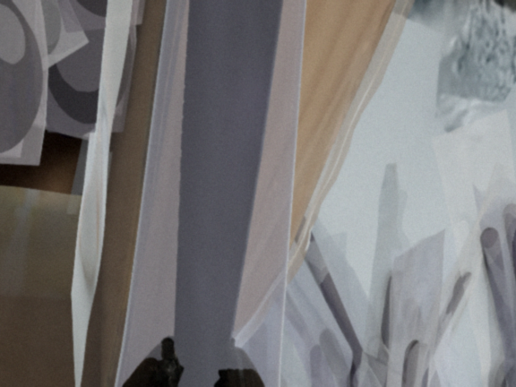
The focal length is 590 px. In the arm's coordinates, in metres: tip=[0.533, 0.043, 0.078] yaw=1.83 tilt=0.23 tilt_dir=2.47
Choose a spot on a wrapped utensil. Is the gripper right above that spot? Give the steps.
Wrapped utensil: at (465, 155)
Spot straight below the gripper: (168, 216)
Error right in the image ≈ 0.176 m
Error up in the image ≈ -0.020 m (as if seen from straight overhead; perspective puts the point's pixel above the landing spot)
Image right, in the arm's axes = (cos(yaw), sin(yaw)) = (cos(1.83), sin(1.83)) = (-0.256, 0.967)
Image up, in the arm's axes = (-sin(yaw), cos(yaw)) = (-0.967, -0.256)
Move = error right × image right + error up × image up = 0.176 × (-0.256, 0.967) + (-0.020) × (-0.967, -0.256) = (-0.026, 0.175) m
New position = tip + move = (0.533, 0.043) + (-0.026, 0.175) = (0.507, 0.218) m
Distance to move = √((-0.026)² + 0.175²) = 0.177 m
Lined up (within 0.02 m)? 0.177 ≥ 0.02, so no
